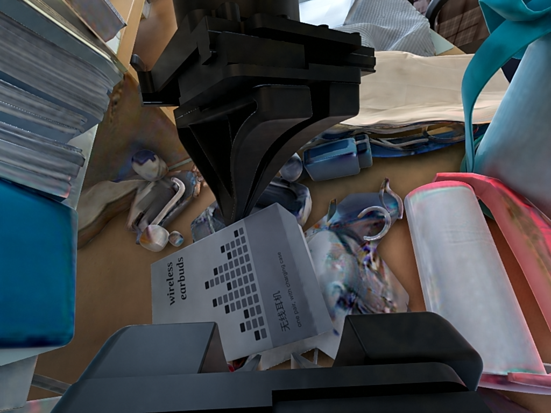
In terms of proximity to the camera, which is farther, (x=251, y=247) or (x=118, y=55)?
(x=118, y=55)

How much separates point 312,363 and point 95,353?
219 millimetres

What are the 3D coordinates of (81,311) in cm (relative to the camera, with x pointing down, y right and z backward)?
(10.5, -19.4, -24.7)

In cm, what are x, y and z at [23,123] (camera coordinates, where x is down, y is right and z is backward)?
(-2.9, -8.8, -8.6)

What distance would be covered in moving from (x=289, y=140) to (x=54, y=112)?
9.5 centimetres

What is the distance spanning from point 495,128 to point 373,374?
17.5cm

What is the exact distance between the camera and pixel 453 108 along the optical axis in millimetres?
199

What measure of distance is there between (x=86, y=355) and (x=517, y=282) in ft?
1.106

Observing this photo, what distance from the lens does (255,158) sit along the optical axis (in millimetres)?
120

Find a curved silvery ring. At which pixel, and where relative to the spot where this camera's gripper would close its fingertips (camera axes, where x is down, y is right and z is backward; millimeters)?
[386, 227], offset (-74, 77, -30)

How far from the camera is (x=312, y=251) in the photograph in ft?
0.617

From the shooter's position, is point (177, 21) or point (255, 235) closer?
point (177, 21)

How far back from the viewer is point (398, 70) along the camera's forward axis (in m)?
0.233

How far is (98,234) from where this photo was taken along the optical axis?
0.294 m

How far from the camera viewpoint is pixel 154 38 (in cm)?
42.7

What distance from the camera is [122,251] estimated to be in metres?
0.270

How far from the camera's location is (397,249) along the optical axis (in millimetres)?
183

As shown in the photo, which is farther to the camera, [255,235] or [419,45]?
[419,45]
